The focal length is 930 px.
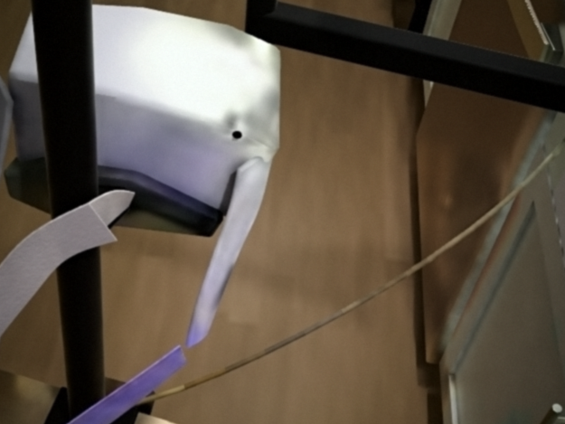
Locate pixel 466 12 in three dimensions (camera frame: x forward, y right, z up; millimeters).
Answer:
(1759, 349, 380)

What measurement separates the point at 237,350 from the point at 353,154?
61.0 centimetres

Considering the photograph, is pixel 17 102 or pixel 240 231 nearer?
pixel 17 102

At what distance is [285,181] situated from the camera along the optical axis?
2.096 metres

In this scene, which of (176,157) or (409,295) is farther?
(409,295)

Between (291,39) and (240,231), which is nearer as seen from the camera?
(240,231)

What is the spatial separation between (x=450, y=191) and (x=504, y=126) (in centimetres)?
30.9

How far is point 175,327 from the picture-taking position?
5.952 feet

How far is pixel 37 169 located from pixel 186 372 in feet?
4.026

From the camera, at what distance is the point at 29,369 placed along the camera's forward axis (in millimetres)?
1722

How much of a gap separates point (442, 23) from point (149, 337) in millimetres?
946

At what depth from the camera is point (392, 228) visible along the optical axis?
2.040 meters

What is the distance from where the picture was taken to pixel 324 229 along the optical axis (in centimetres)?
201.8

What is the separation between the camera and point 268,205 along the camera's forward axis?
2044 mm

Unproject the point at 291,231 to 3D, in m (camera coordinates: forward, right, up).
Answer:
(2.002, 0.020, -0.043)

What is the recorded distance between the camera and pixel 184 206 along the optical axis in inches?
23.39

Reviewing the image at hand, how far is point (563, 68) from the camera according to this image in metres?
0.644
